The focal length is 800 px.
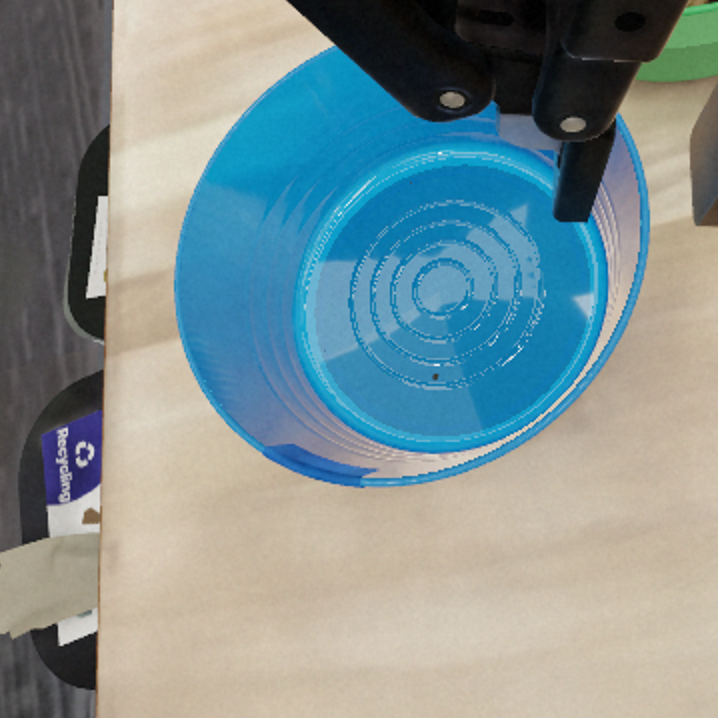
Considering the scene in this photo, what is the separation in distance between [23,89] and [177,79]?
1746 mm

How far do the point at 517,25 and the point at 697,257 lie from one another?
0.12 m

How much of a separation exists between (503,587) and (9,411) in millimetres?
1535

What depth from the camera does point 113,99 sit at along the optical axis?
0.30m

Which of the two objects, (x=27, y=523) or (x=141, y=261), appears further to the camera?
(x=27, y=523)

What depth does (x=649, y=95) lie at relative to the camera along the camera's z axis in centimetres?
22.4

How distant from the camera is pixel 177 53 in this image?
29.8 centimetres

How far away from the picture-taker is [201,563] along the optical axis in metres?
0.24

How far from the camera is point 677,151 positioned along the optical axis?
0.711ft

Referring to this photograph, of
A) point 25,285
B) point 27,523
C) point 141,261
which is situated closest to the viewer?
point 141,261

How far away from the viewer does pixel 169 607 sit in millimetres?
242

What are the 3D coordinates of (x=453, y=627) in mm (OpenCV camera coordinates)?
(25, 67, 210)

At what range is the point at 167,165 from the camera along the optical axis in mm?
286

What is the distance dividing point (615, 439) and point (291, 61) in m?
0.17

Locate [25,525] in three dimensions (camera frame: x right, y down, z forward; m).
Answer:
(-0.332, 0.161, 0.852)

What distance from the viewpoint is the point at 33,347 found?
63.04 inches

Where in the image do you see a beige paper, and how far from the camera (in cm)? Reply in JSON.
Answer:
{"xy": [69, 565], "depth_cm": 80.1}

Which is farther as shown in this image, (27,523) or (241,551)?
(27,523)
